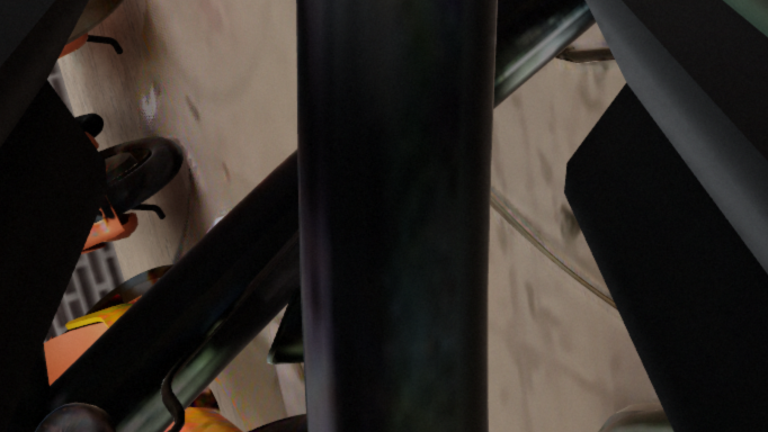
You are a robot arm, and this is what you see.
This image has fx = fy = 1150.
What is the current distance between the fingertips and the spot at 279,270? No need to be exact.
23 cm
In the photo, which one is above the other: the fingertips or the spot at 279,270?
the fingertips
